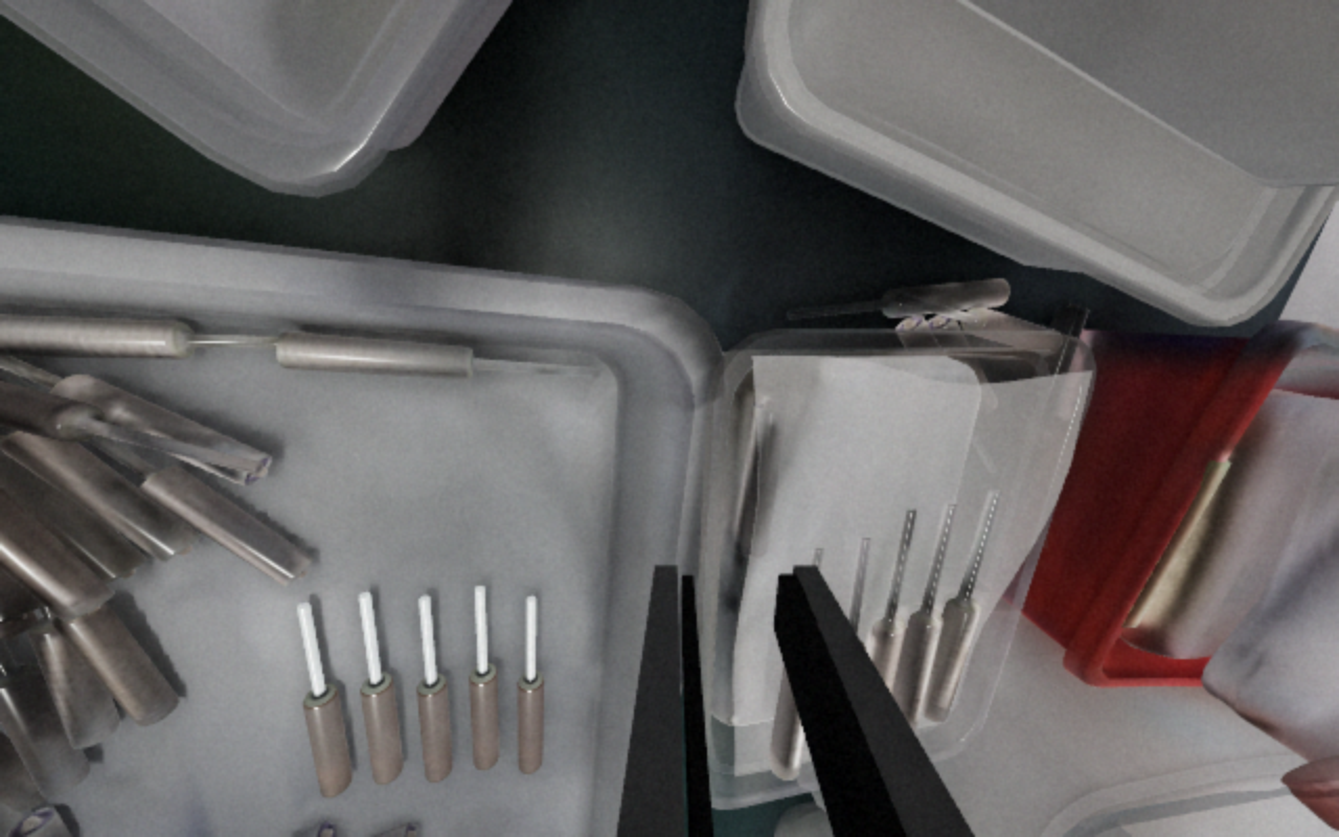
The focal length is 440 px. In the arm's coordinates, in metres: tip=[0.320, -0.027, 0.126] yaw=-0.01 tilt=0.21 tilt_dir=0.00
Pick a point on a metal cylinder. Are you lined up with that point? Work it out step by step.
Metal cylinder: at (231, 519)
Going straight down, the gripper lands at: (676, 481)
Offset right in the image: about -0.133 m
Offset up in the image: about -0.016 m
Image right, in the arm's axes = (cos(yaw), sin(yaw)) = (cos(-0.01), sin(-0.01)) = (1.000, -0.010)
Image up, in the arm's axes = (-sin(yaw), cos(yaw)) = (0.010, 1.000)
Move = offset right * image right + offset up * image up = -0.133 * (1.000, -0.010) + (-0.016) * (0.010, 1.000) = (-0.133, -0.015) m
Target = tip + move = (0.320, -0.027) + (-0.133, -0.015) = (0.187, -0.042) m
Distance to move = sqrt((-0.133)^2 + (-0.015)^2) = 0.134 m
Lined up (within 0.02 m)? 0.134 >= 0.02, so no
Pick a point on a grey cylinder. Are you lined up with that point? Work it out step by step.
Grey cylinder: at (442, 363)
Going straight down, the gripper lands at: (676, 481)
Offset right in the image: about -0.064 m
Offset up in the image: about 0.030 m
Image right, in the arm's axes = (cos(yaw), sin(yaw)) = (cos(-0.01), sin(-0.01)) = (1.000, -0.010)
Image up, in the arm's axes = (-sin(yaw), cos(yaw)) = (0.010, 1.000)
Move = offset right * image right + offset up * image up = -0.064 * (1.000, -0.010) + 0.030 * (0.010, 1.000) = (-0.064, 0.031) m
Target = tip + move = (0.320, -0.027) + (-0.064, 0.031) = (0.256, 0.004) m
Distance to move = sqrt((-0.064)^2 + 0.031^2) = 0.071 m
Lined up (within 0.02 m)? 0.071 >= 0.02, so no
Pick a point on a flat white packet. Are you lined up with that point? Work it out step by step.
Flat white packet: at (973, 440)
Going straight down, the gripper lands at: (676, 481)
Offset right in the image: about 0.082 m
Offset up in the image: about 0.012 m
Image right, in the arm's axes = (cos(yaw), sin(yaw)) = (cos(-0.01), sin(-0.01)) = (1.000, -0.010)
Image up, in the arm's axes = (-sin(yaw), cos(yaw)) = (0.010, 1.000)
Move = offset right * image right + offset up * image up = 0.082 * (1.000, -0.010) + 0.012 * (0.010, 1.000) = (0.082, 0.011) m
Target = tip + move = (0.320, -0.027) + (0.082, 0.011) = (0.402, -0.016) m
Distance to move = sqrt(0.082^2 + 0.011^2) = 0.083 m
Lined up (within 0.02 m)? 0.083 >= 0.02, so no
